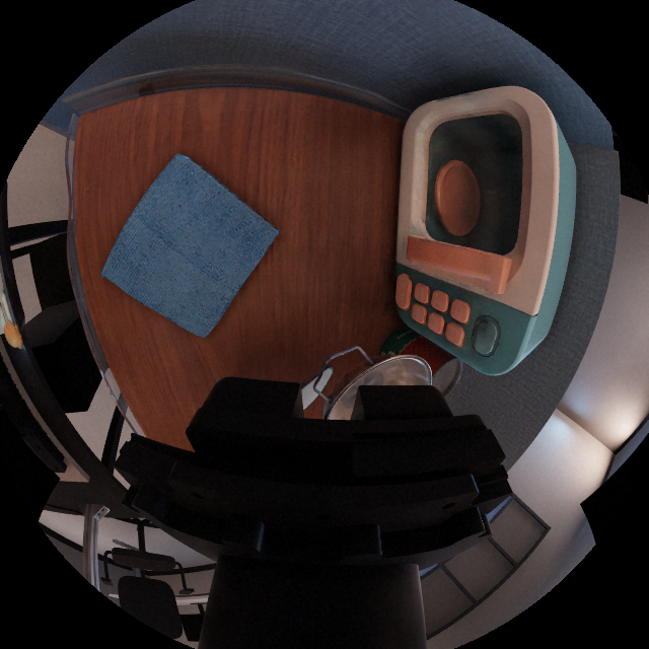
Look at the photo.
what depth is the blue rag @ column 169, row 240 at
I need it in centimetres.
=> 13.8 centimeters.
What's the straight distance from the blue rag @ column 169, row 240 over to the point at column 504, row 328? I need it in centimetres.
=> 24.6 centimeters.
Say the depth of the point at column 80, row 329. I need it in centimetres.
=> 34.4 centimeters.
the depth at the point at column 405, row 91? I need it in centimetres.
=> 15.5 centimeters.
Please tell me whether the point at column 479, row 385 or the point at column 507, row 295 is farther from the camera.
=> The point at column 479, row 385.
